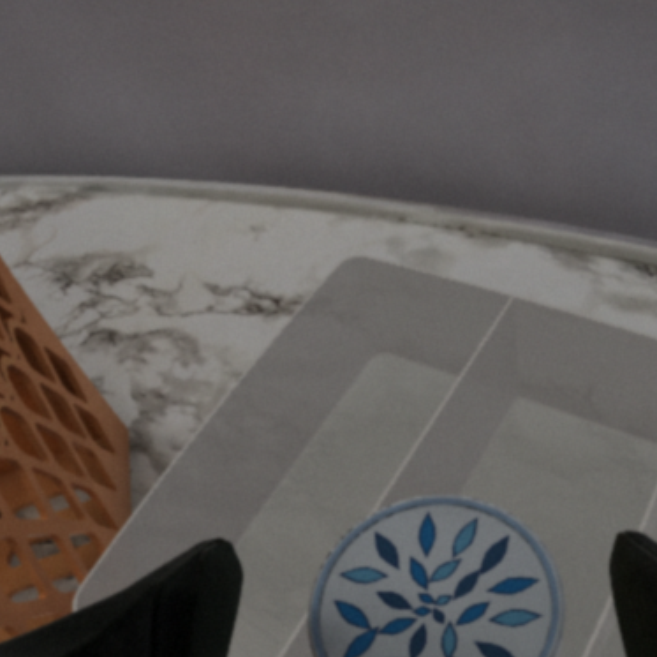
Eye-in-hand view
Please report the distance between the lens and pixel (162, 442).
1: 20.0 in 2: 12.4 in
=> 2: 12.4 in
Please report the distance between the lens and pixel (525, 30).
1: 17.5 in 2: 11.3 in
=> 2: 11.3 in
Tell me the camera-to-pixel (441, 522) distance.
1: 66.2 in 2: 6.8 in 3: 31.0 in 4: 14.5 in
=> 2: 6.8 in
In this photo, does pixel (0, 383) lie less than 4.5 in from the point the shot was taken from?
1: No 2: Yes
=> 1: No
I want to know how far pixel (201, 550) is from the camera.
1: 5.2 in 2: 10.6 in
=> 1: 5.2 in
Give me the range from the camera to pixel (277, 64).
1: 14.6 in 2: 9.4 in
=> 1: 14.6 in
